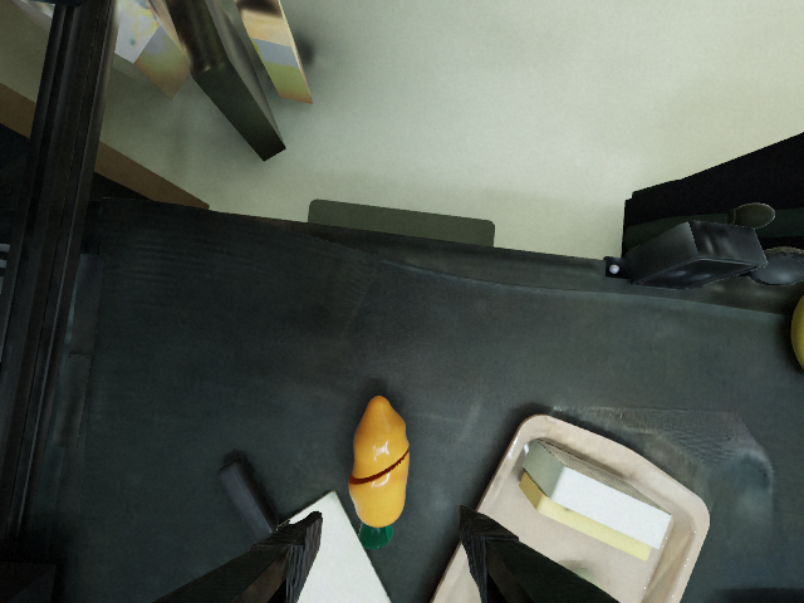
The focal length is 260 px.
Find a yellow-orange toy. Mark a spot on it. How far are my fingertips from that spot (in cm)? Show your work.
Where the fingertips would meet: pixel (390, 516), depth ≈ 11.4 cm
Yellow-orange toy: pixel (374, 457), depth ≈ 14.8 cm
Forward = object depth − fingertip depth = 14.8 − 11.4 = 3.4 cm
Right of the fingertips ≈ -1.1 cm
Down from the fingertips ≈ -0.6 cm
Total distance = √(forward² + right² + down²) = √(3.4² + (-1.1)² + (-0.6)²) = 3.6 cm
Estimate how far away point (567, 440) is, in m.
0.176
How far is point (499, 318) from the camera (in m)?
0.190
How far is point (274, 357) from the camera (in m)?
0.182
